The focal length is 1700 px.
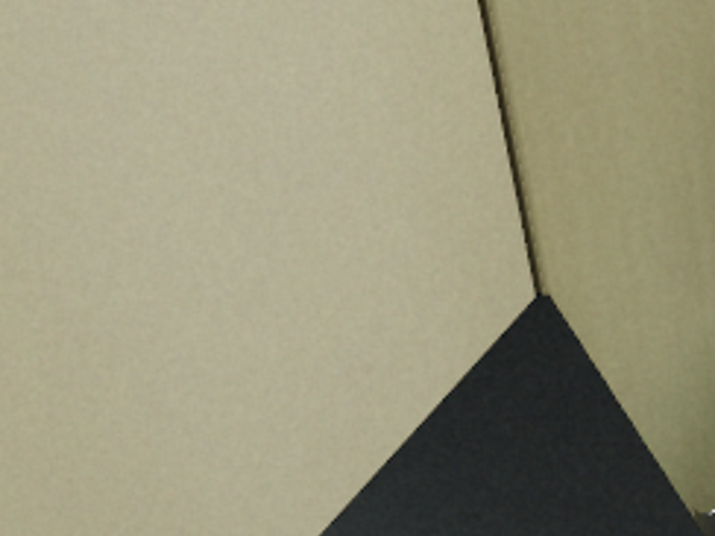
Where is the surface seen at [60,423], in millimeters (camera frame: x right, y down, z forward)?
(-80, 42, 454)

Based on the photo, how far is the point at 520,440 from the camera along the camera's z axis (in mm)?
607

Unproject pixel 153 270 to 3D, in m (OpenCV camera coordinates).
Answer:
(-0.056, 0.001, 0.469)

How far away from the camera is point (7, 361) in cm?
43.4

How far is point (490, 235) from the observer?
0.601 m

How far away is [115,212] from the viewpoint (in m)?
0.452

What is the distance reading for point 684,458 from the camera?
0.772m

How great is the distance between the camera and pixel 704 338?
0.758 m

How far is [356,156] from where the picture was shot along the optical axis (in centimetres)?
52.9

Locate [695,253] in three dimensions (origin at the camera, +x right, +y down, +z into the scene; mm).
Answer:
(146, -6, 731)

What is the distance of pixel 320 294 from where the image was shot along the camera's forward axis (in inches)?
20.92

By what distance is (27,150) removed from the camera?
42.3 centimetres
